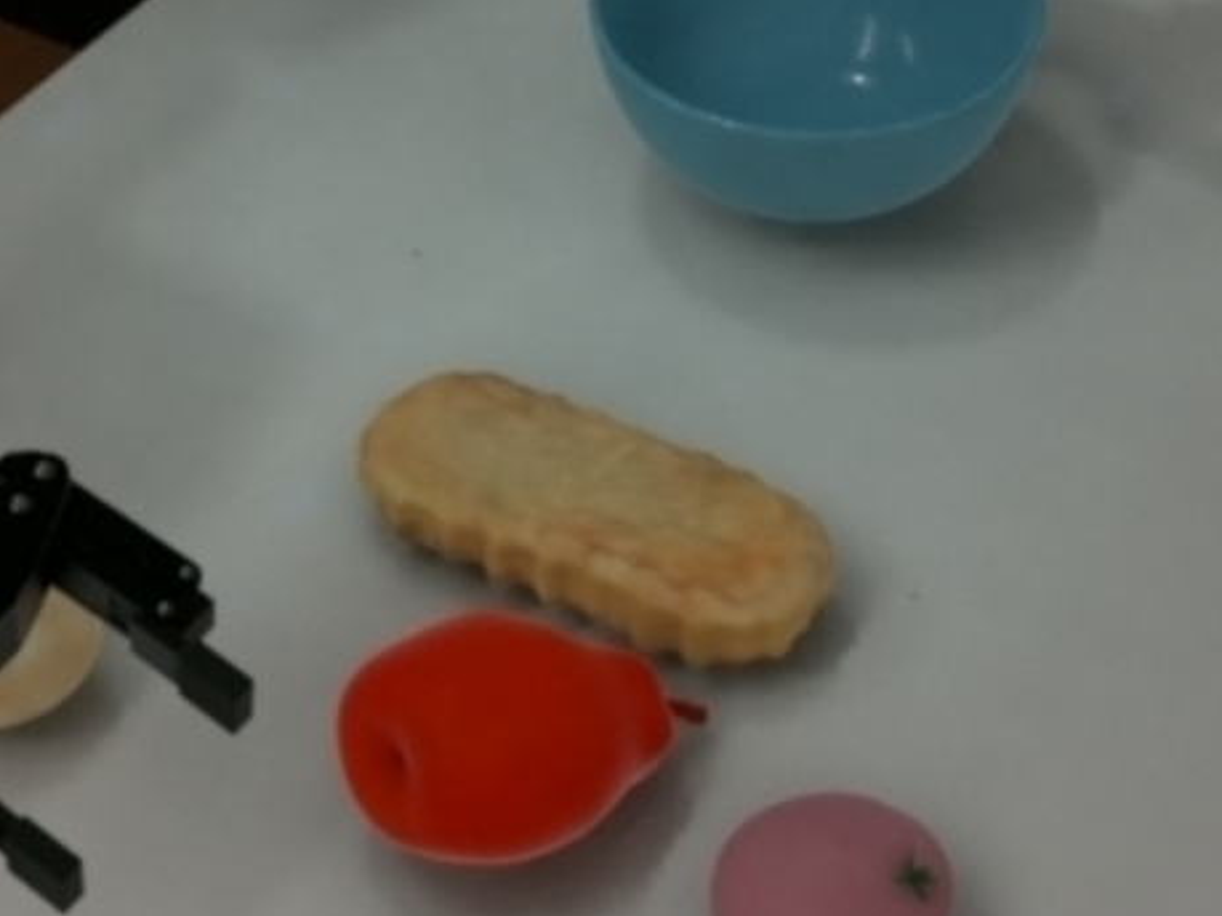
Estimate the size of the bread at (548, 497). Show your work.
Physical span ≈ 15.1 cm
Edge pixels: (370, 421), (815, 612)
Span in the image = √((815 - 370)² + (612 - 421)²) = 484 px
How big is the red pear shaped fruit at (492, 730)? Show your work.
Physical span ≈ 7.8 cm
Edge pixels: (380, 834), (589, 641)
Span in the image = √((589 - 380)² + (834 - 641)²) = 284 px
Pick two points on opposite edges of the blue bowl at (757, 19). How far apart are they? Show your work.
Physical span ≈ 14.3 cm
Edge pixels: (597, 49), (1038, 49)
Span in the image = 1038 - 597 = 441 px
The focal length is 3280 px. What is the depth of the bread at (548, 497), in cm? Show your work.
Depth = focal length × physical span / span in the image = 3280 × 15.1 / 484 = 102.3 cm
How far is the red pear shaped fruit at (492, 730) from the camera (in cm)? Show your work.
Depth = focal length × physical span / span in the image = 3280 × 7.8 / 284 = 90.1 cm
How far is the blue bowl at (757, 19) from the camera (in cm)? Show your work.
Depth = focal length × physical span / span in the image = 3280 × 14.3 / 441 = 106.4 cm
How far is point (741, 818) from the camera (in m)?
0.916
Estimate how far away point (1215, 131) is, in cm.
114.0
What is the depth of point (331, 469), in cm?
103.0
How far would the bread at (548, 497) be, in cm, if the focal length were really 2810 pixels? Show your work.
Depth = focal length × physical span / span in the image = 2810 × 15.1 / 484 = 87.7 cm
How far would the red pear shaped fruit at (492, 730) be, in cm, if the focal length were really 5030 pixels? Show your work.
Depth = focal length × physical span / span in the image = 5030 × 7.8 / 284 = 138.1 cm
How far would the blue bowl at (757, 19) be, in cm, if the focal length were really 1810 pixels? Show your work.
Depth = focal length × physical span / span in the image = 1810 × 14.3 / 441 = 58.7 cm
